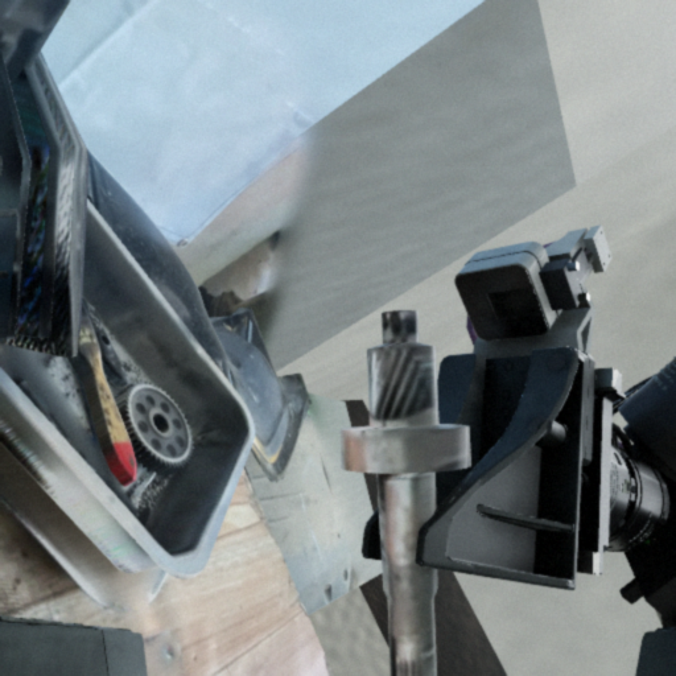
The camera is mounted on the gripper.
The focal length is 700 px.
Need the farther of the splined shaft at pixel <423, 446> and the paint brush at pixel <124, 461> from the camera.
1: the paint brush
2: the splined shaft
1
what depth is the gear wheel at pixel <149, 427> at
1: 1.9 in
2: 19.6 in
3: 9.0 in
4: 4.2 in
2
Looking at this photo, what's the depth of the point at <543, 386>?
1: 11.9 in
2: 2.7 in
3: 5.6 in
4: 1.3 in
1
In terms of distance to the camera, which is greater: the point at <655, 506> or the point at <342, 508>?
1: the point at <342, 508>
2: the point at <655, 506>
1
what's the real distance the paint brush at pixel <124, 461> to the splined shaft at pixel <423, 446>
1: 10.9 in
2: 29.7 in
3: 18.0 in
1
how far away is the point at <210, 392> from the camera in this shot
1: 21.9 in
2: 12.8 in
1
How far does the point at <543, 386> sit from the gear wheel at pixel <149, 427>?
1: 11.7 in
2: 17.8 in
3: 7.8 in
1
